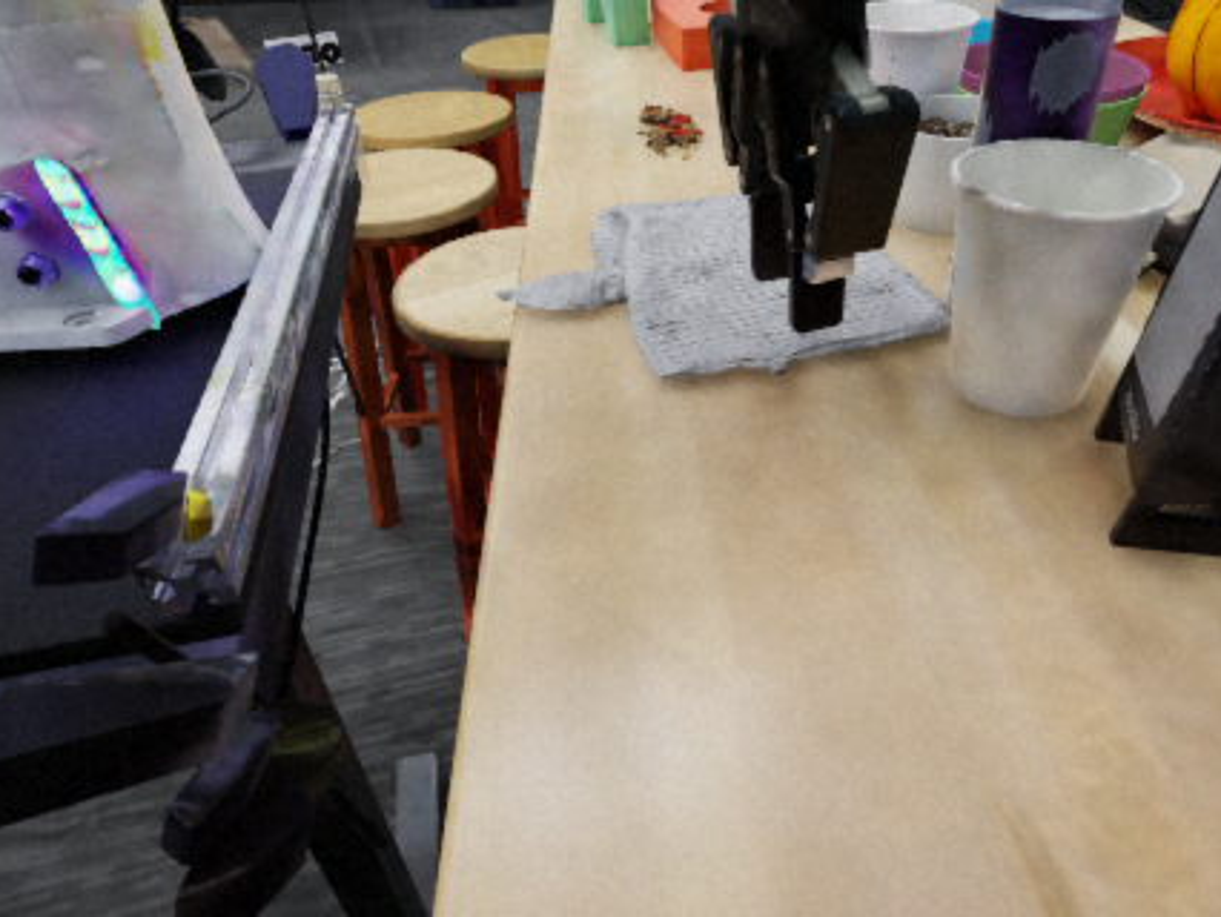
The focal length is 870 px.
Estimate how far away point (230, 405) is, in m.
0.387
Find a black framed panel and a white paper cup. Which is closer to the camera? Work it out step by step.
Black framed panel: at (1219, 368), depth: about 24.8 cm
White paper cup: at (1038, 213), depth: about 29.1 cm
Depths: 24.8 < 29.1
Closer: black framed panel
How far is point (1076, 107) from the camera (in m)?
0.346
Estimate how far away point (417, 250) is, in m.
2.029
